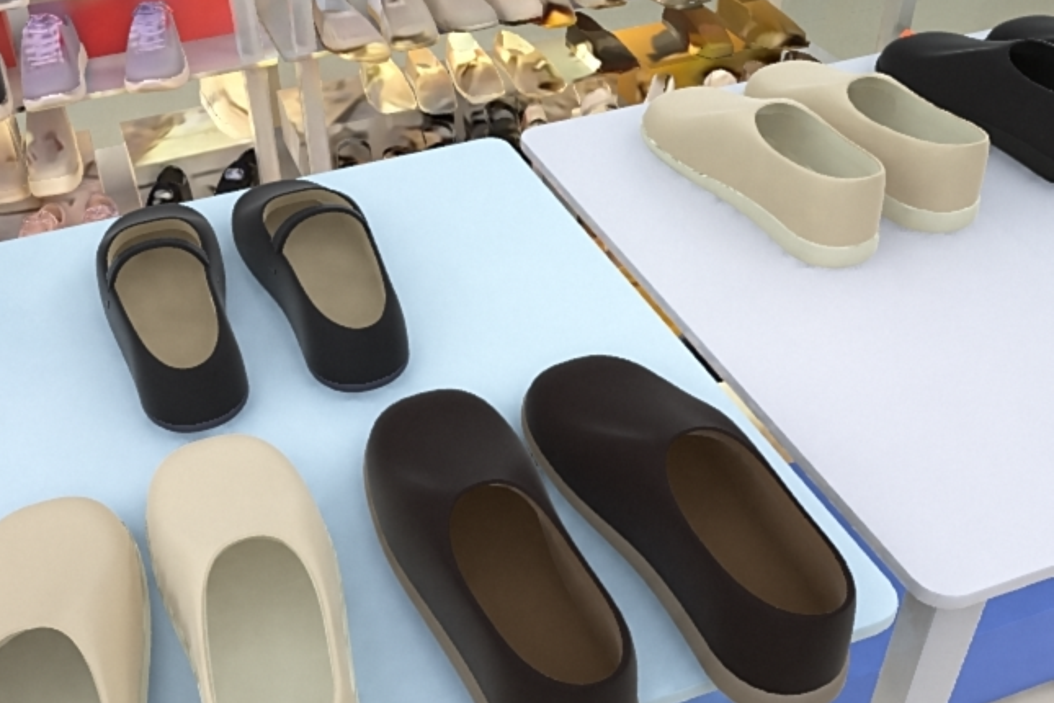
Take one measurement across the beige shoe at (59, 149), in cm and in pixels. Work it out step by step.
True size ~ 9.0 cm
Endpoints: (26, 155), (78, 147)
Size in the image = sqrt((78 - 26)**2 + (155 - 147)**2) = 53 px
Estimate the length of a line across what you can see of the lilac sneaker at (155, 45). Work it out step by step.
True size ~ 8.1 cm
Endpoints: (127, 48), (180, 44)
Size in the image = sqrt((180 - 127)**2 + (48 - 44)**2) = 53 px
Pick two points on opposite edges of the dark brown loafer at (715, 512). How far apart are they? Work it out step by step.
True size ~ 7.9 cm
Endpoints: (639, 575), (772, 467)
Size in the image = sqrt((772 - 639)**2 + (575 - 467)**2) = 171 px
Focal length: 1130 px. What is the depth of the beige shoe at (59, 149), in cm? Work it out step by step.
Distance from the camera = focal length * true size / size in the image = 1130 * 9.0 / 53 = 191.9 cm
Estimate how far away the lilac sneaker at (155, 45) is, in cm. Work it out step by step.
Distance from the camera = focal length * true size / size in the image = 1130 * 8.1 / 53 = 172.7 cm
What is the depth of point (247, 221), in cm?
73.8
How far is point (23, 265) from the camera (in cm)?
78.0
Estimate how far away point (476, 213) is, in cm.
80.0
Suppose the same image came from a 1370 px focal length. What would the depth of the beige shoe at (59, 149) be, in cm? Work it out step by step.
Distance from the camera = focal length * true size / size in the image = 1370 * 9.0 / 53 = 232.6 cm
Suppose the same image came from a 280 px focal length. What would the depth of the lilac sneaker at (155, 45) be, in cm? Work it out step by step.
Distance from the camera = focal length * true size / size in the image = 280 * 8.1 / 53 = 42.8 cm
